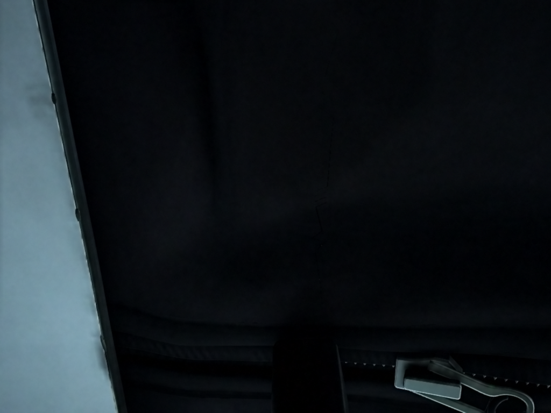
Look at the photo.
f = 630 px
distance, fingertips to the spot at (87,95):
0.07 m
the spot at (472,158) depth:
0.12 m
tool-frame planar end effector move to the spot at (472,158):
right by 0.03 m and up by 0.05 m
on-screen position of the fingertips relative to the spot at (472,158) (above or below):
below
